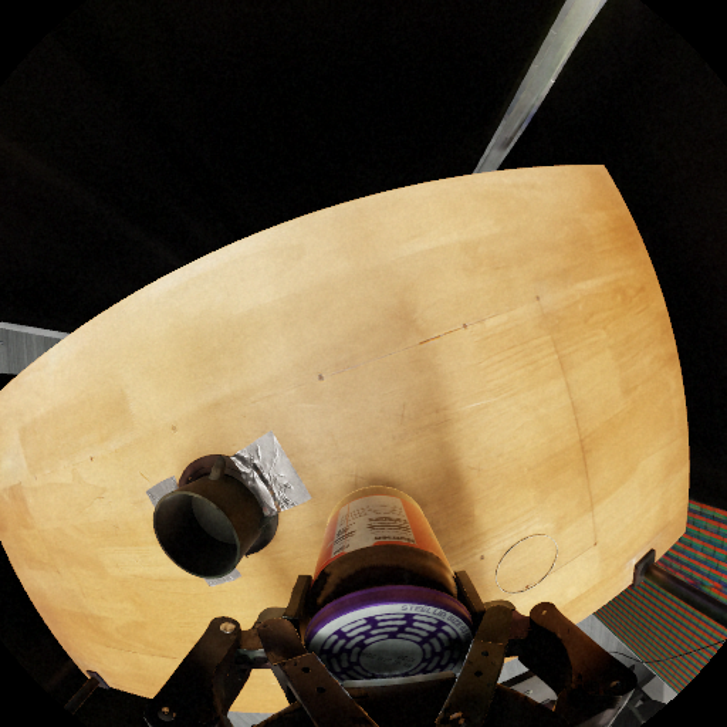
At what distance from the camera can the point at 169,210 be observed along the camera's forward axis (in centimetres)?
43.4

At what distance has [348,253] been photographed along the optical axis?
0.271m

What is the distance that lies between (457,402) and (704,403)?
0.501 meters

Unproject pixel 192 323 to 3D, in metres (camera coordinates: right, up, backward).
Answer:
(-0.161, 0.038, -0.264)

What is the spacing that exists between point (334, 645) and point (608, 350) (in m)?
0.361

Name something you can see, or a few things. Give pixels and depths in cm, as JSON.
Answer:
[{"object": "short silver tape", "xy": [270, 474], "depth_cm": 25.9}, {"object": "black jar holder", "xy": [209, 510], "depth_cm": 25.3}]

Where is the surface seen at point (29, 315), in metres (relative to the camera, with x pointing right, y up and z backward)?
(-0.859, 0.122, -0.471)

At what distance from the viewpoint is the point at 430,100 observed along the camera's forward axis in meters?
0.417

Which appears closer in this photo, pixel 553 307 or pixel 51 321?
pixel 553 307

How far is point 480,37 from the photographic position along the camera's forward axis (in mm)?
260

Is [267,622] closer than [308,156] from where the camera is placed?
Yes

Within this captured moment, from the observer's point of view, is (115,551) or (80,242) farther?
(80,242)

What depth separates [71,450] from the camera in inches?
9.94

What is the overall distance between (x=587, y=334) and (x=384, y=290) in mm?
222

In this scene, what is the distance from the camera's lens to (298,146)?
1.541 ft

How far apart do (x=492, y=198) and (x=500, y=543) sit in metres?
0.355

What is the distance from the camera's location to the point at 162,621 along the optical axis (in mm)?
245

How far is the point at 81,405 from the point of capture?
25.6 cm
